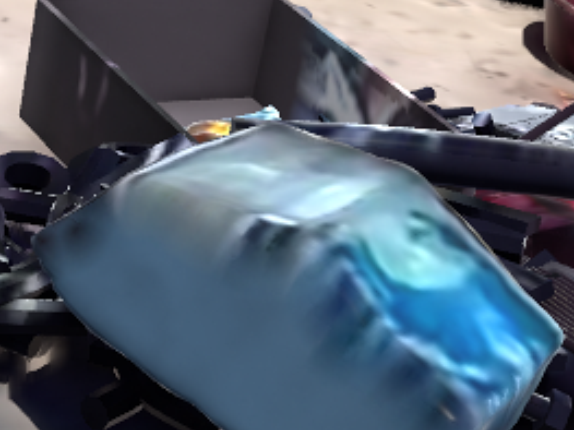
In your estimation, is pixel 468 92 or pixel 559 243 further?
pixel 468 92

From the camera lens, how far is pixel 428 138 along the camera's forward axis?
62.3 centimetres

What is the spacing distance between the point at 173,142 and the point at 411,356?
179 mm

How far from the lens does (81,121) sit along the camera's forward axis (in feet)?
2.272

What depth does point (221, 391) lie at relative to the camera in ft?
1.570

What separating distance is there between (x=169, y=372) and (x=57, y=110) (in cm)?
24.4

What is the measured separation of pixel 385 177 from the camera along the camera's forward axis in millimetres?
533

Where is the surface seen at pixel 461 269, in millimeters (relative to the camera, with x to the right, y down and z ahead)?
(48, 15, 504)

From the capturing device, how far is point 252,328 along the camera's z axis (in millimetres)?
480

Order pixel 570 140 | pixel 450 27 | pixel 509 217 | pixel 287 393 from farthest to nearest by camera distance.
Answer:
pixel 450 27 → pixel 570 140 → pixel 509 217 → pixel 287 393

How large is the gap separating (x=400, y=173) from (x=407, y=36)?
1.285ft

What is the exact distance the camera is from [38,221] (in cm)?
59.7

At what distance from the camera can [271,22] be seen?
780 mm

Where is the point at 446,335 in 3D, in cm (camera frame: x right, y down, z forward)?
(4.1, 3.1, 47.5)

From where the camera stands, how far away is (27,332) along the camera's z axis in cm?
55.1

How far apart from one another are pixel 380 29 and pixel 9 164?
338 millimetres
